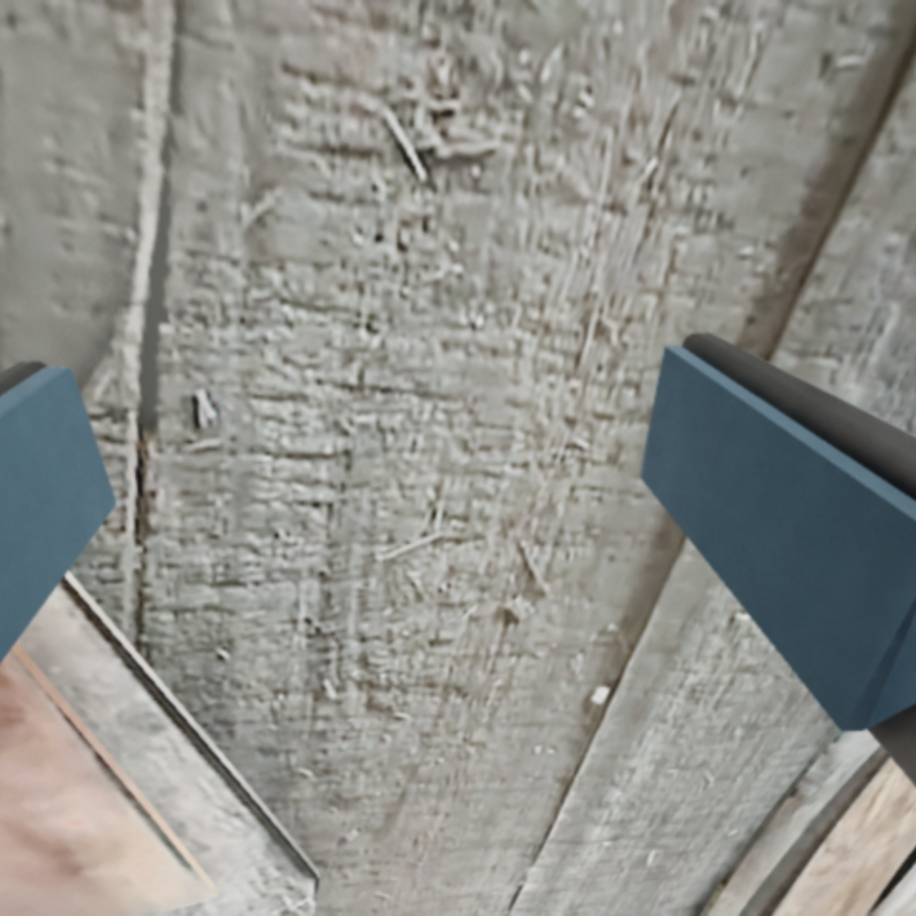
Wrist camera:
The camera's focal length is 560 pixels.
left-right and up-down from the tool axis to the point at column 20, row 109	Left 3.0 in and up 1.6 in
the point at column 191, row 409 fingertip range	4.0 in
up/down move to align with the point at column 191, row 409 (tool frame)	Down 1.3 in
